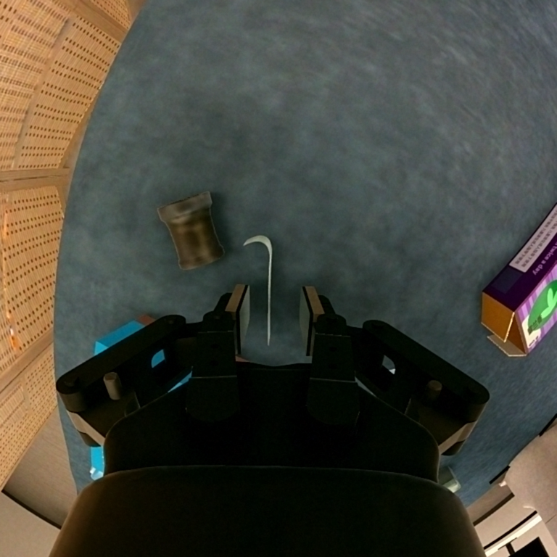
Prompt: Does the camera see the spot at pixel 526,281 from a shorter distance than the spot at pixel 286,395? Return a boolean.
Response: False

Prompt: Find the real distance, not the image one, between the off-white strip located at 263,239 and the dark brown stopper located at 191,236. Reply in plain English.
Response: Straight line: 3.9 cm.

Prompt: Depth to the dark brown stopper located at 191,236, please. Reply in plain English.
Response: I'd estimate 13.3 cm.

Prompt: How far is the off-white strip located at 263,239 from where the picture was taken? Reply in plain English.
Response: About 15.0 cm.

Prompt: Camera-to-spot at pixel 153,328 range? Reply in plain English.
Response: The camera is 9.9 cm from the spot at pixel 153,328.

Prompt: Where along the depth axis is the spot at pixel 332,370, counting from the camera? Reply in plain English.
Response: I'd estimate 7.3 cm.

Prompt: what is distance of the spot at pixel 202,194 to the camera
Reply in plain English.
Response: Approximately 13.0 cm.

